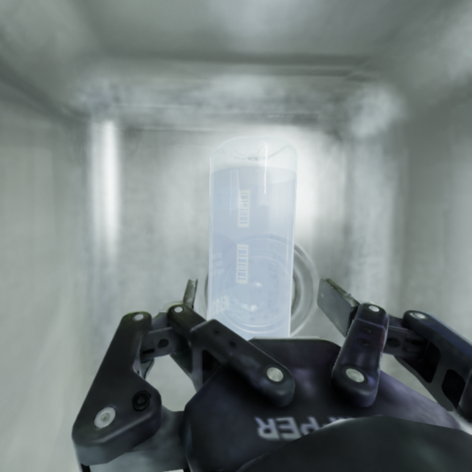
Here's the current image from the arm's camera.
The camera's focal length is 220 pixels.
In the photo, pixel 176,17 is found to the left of the gripper.
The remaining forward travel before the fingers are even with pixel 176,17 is 1.7 centimeters.
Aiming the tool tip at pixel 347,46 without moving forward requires 6.5 centimeters right and 16.8 centimeters up.
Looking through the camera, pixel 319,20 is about 14.1 centimeters away.
